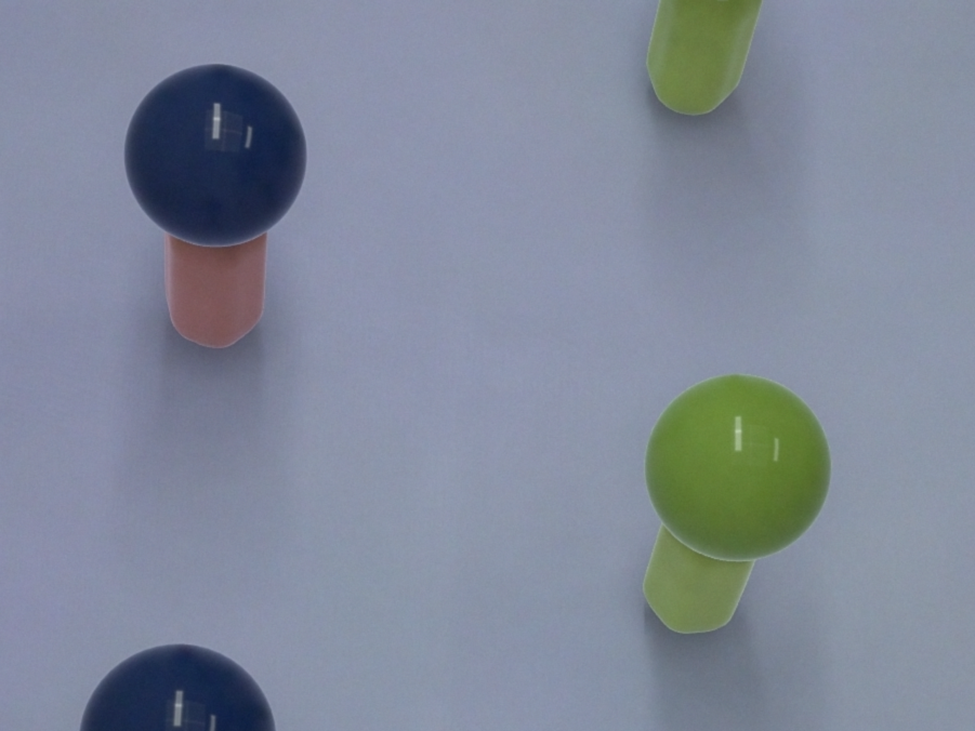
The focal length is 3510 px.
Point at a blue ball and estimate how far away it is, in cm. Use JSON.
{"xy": [208, 178], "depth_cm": 65.2}
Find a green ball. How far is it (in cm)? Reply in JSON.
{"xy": [705, 451], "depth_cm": 63.6}
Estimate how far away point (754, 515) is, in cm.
63.6
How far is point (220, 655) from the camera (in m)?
0.62
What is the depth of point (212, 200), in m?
0.65
